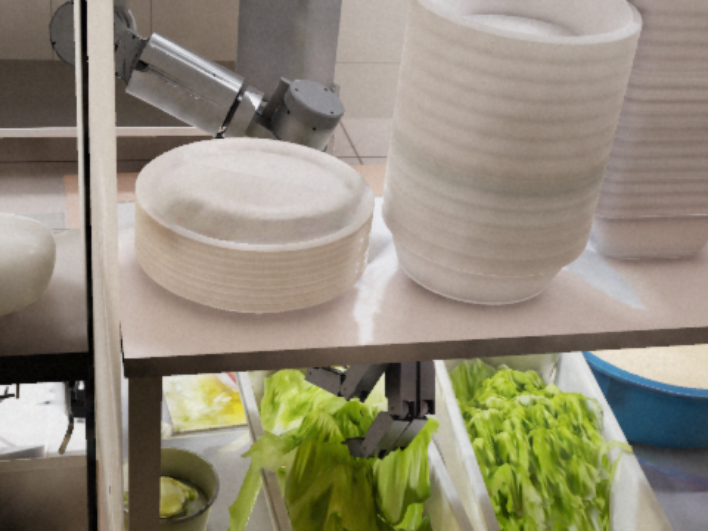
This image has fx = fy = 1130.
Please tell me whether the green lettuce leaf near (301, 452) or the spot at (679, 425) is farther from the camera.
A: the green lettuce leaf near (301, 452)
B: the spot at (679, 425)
B
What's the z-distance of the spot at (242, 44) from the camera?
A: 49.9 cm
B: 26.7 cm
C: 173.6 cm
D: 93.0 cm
C
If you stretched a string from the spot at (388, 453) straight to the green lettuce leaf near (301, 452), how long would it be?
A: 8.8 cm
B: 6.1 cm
A
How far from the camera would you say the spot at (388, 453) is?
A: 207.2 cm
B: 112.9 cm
B
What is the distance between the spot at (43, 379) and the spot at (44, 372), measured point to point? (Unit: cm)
0.8 cm
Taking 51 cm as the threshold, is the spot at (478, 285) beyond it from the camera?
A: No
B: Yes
B
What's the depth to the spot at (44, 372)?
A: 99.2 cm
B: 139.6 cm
A
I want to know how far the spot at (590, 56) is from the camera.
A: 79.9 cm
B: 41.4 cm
A
